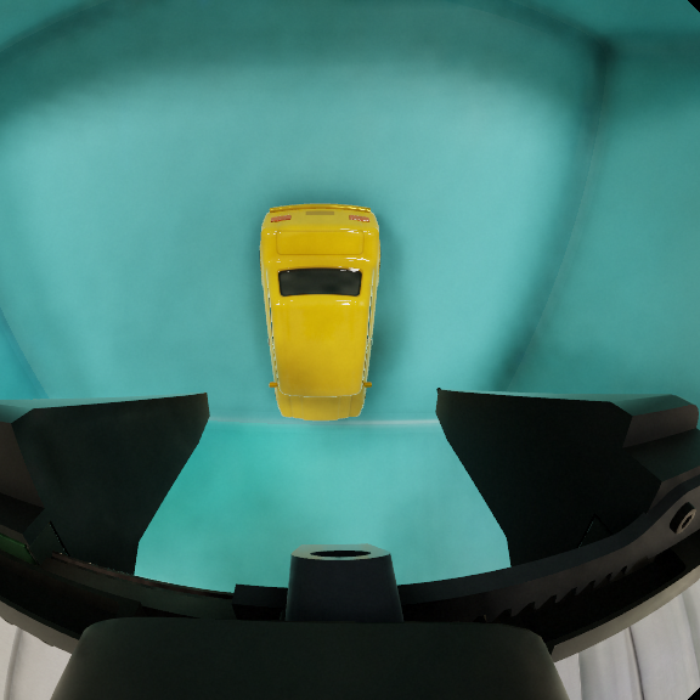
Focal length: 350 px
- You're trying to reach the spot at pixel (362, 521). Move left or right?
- I'm going with right.
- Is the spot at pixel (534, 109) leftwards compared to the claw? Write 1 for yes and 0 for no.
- 0
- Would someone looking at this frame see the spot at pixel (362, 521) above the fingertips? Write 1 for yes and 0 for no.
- 0.
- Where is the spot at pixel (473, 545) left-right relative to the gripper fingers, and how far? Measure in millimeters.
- For the spot at pixel (473, 545): 80 mm to the right.
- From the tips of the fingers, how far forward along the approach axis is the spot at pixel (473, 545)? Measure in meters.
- Looks like 0.007 m.
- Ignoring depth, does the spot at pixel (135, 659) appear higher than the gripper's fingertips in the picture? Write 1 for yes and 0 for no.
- 0.
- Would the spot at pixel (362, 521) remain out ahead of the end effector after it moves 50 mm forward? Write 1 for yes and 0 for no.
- 0
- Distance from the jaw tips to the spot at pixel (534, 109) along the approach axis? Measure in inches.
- 0.3 in more.
